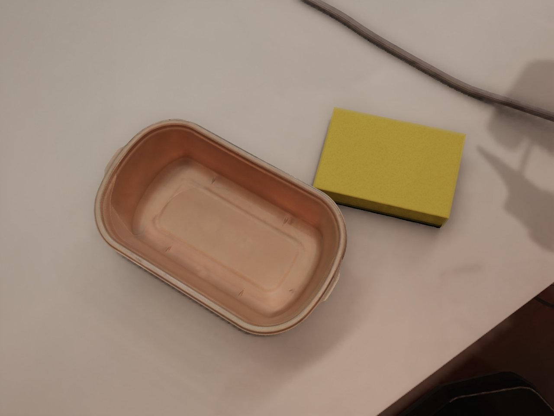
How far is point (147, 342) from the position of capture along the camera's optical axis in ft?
1.493

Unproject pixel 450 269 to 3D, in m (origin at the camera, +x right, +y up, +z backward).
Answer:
(0.135, -0.048, -0.455)

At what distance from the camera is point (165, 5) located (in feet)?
1.768

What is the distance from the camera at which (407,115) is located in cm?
49.3

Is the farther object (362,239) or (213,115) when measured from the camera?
(213,115)

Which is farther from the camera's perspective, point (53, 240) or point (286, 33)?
point (286, 33)

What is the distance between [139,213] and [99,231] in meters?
0.054

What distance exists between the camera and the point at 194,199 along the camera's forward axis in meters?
0.482

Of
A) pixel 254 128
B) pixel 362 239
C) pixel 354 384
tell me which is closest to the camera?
pixel 354 384

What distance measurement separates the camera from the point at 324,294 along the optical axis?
40.8 centimetres

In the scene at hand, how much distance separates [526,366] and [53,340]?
3.163 ft

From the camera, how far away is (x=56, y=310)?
467mm

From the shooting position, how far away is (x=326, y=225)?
1.450ft

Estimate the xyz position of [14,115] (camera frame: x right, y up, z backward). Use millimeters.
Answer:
(-234, 82, -518)

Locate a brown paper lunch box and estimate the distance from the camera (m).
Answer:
[253,225], 0.473 m

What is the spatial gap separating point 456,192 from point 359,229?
8.5 centimetres

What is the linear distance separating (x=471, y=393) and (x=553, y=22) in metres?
0.722

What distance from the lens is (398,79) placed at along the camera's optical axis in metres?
0.503
